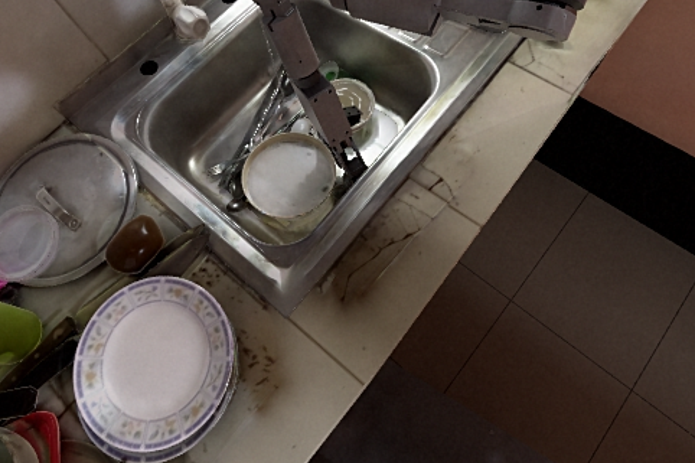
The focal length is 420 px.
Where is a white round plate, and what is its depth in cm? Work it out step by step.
Position in the image: (144, 348)
Edges: (98, 309), (208, 419)
Span in the image = sqrt((208 - 98)**2 + (419 - 309)**2) = 156 px
True span ~ 19.2 cm
Depth = focal length * true span / span in the image = 420 * 19.2 / 156 = 51.7 cm
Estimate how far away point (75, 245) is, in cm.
59.8
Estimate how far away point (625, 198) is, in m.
1.367
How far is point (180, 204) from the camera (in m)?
0.616
